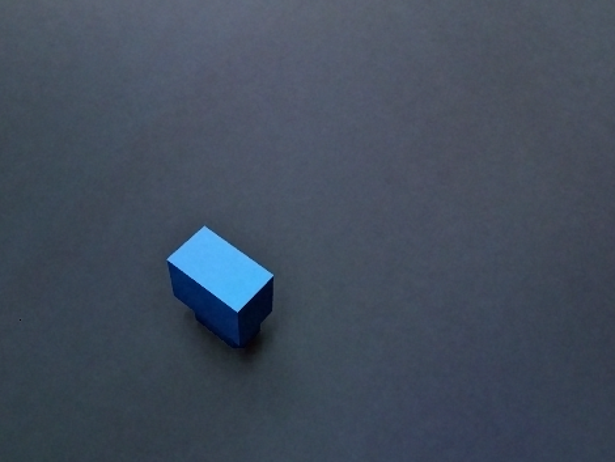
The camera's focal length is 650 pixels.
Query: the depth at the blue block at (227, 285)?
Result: The blue block at (227, 285) sits about 5.6 inches away.
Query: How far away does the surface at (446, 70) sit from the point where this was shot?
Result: Estimated at 9.0 inches.
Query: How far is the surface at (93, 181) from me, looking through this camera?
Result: Maybe 7.5 inches.
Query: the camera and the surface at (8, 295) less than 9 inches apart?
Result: yep
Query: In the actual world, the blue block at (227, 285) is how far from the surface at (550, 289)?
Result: Just about 3.6 inches.
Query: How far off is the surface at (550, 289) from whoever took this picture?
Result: It's 7.0 inches away.
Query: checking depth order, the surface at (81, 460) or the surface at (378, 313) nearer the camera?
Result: The surface at (81, 460) is closer.
